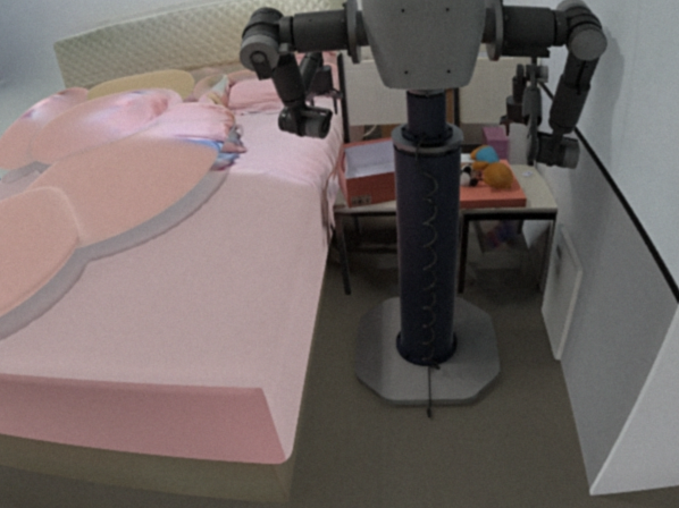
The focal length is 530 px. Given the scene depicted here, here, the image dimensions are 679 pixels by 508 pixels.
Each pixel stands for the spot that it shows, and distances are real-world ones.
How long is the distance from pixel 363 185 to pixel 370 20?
2.515 ft

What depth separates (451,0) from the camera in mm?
1035

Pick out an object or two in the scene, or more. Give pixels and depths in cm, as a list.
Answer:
- flat rectangular panel (559, 273): 166.6 cm
- pink bedding (141, 147): 182.0 cm

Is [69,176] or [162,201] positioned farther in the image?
[69,176]

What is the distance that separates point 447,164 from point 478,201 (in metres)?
0.51

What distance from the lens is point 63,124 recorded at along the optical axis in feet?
6.72

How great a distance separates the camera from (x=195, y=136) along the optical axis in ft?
6.13

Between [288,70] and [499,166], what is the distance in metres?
0.84

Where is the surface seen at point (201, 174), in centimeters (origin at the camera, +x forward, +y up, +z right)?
(167.3, 26.6, -45.1)

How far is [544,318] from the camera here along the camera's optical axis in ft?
6.11

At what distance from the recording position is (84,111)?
2.09 metres

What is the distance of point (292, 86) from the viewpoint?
4.540 ft

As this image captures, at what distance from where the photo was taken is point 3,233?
56.00 inches

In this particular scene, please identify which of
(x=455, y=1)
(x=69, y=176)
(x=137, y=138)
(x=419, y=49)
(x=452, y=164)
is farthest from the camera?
(x=137, y=138)

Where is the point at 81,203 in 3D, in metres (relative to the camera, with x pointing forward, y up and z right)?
(1.547, 0.173, -0.828)

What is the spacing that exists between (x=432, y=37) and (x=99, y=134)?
4.768ft

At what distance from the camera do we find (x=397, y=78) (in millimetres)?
1163

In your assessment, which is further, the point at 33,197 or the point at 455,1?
the point at 33,197
